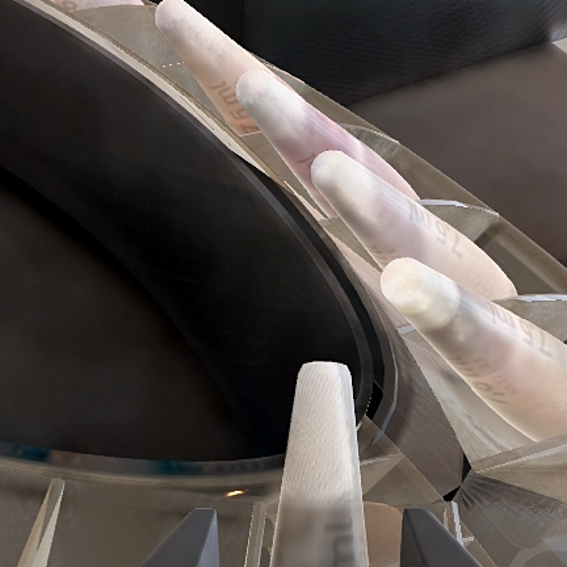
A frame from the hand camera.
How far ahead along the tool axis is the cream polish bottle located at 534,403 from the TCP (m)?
About 0.073 metres.
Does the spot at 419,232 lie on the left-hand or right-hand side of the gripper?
Right.
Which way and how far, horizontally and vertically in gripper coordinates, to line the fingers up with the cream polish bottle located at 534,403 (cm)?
Right 4.8 centimetres and down 2.5 centimetres.
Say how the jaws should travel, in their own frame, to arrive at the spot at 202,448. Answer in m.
Left 0.024 metres, down 0.042 metres and forward 0.081 metres.
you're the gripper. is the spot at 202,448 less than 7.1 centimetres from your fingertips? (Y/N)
N.
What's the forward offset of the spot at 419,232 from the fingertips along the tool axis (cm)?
About 9.5 centimetres.
